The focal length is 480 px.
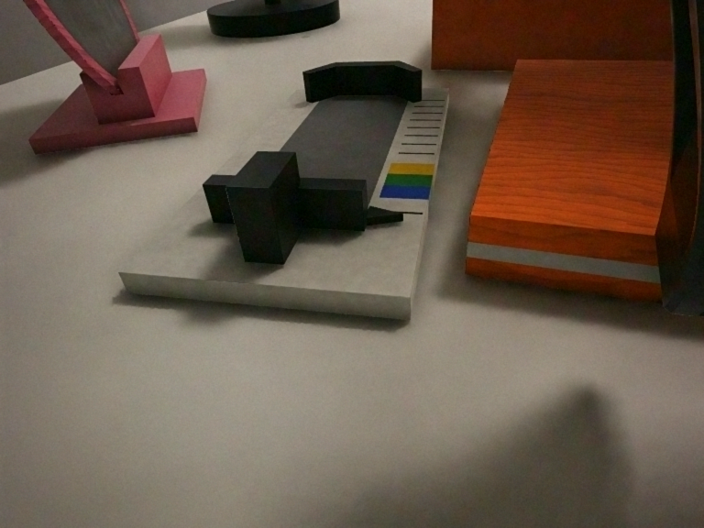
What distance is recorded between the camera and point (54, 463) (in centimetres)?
9.8

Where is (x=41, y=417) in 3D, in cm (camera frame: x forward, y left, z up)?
(10.8, 7.0, -3.5)

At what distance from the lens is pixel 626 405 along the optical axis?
9.9cm

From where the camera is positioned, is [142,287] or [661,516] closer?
[661,516]

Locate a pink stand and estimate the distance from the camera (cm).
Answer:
(110, 118), 24.2 cm

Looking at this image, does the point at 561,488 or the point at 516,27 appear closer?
the point at 561,488

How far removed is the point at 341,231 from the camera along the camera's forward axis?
14.5cm

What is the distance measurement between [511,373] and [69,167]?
21.6 cm

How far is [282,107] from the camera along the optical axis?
9.55 inches

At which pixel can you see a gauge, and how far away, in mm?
(359, 139), 201 mm

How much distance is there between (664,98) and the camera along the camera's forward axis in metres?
0.180

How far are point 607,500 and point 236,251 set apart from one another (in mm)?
107

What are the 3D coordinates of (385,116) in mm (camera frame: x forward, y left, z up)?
(221, -16, 68)

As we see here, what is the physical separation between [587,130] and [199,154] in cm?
16.4

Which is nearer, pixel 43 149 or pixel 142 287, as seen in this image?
pixel 142 287

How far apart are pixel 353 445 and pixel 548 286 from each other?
70mm

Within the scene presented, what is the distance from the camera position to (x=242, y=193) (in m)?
0.121

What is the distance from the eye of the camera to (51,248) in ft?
0.543

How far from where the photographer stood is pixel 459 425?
0.322 ft
